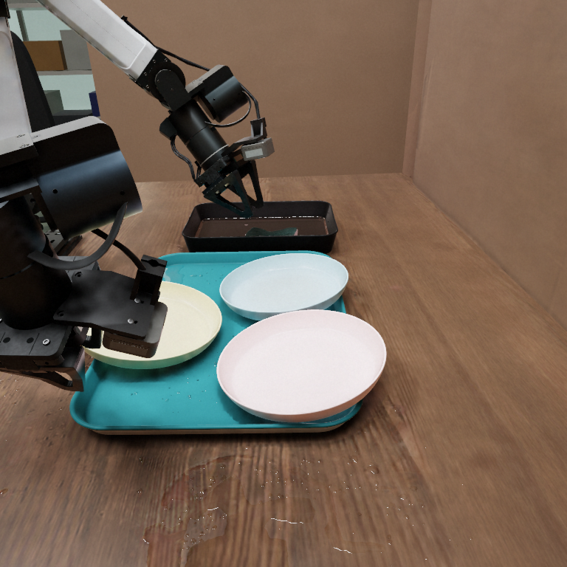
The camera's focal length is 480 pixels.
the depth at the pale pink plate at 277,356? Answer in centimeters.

56

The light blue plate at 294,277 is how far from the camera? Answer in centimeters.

73

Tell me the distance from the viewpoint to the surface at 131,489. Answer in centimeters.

42

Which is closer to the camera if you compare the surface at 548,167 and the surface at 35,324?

surface at 35,324

